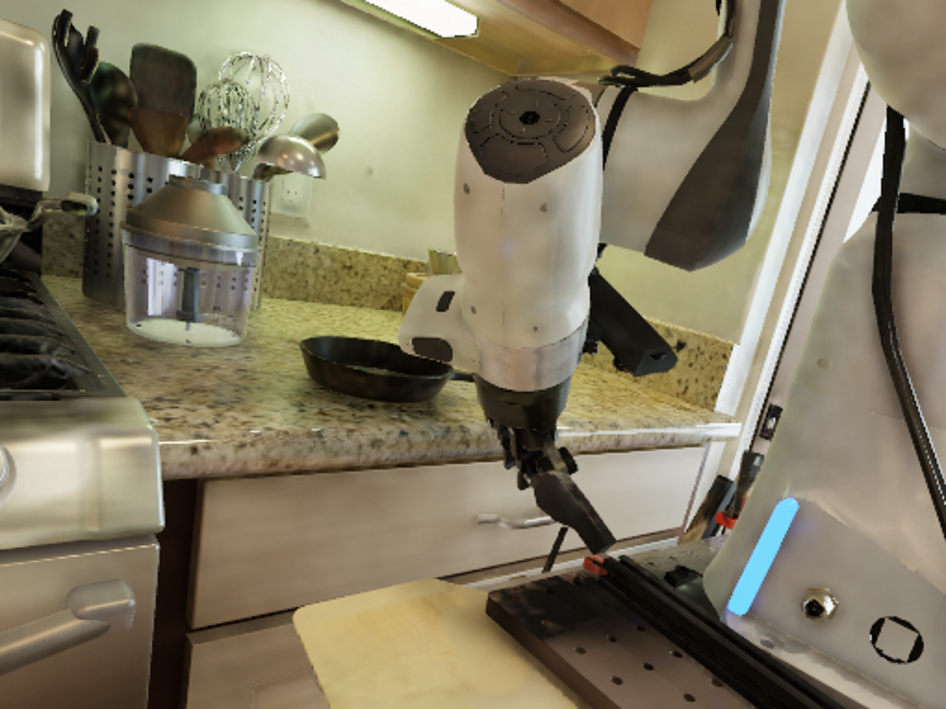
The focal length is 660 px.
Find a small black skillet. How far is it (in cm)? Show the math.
Position in the image: (351, 375)
Edge pixels: (304, 358), (446, 382)
Span in the image = √((446 - 304)² + (382 - 358)²) = 144 px
Actual span ≈ 13.9 cm
Depth = focal length × actual span / span in the image = 660 × 13.9 / 144 = 63.7 cm
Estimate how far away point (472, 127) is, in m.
0.34
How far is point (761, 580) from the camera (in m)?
0.37
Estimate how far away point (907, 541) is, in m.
0.32
